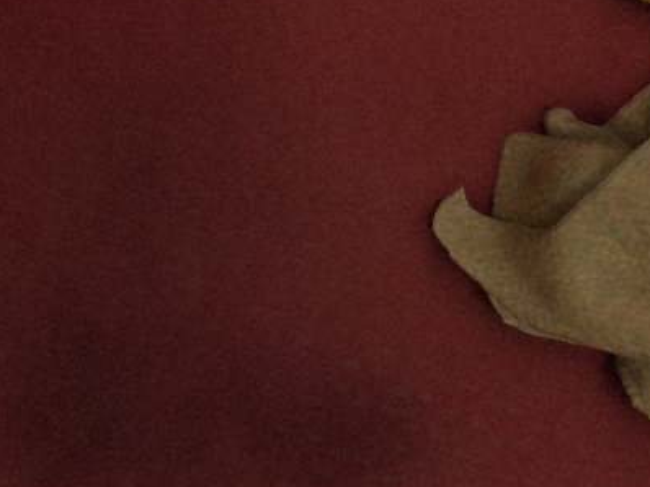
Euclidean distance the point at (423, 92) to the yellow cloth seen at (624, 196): 5.8 cm.
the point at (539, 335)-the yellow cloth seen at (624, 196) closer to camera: The yellow cloth seen at (624, 196).
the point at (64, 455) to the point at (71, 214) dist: 6.8 cm.
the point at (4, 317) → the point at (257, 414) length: 7.5 cm.
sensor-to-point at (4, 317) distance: 20.2 cm.
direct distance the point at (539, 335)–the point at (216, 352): 8.7 cm.
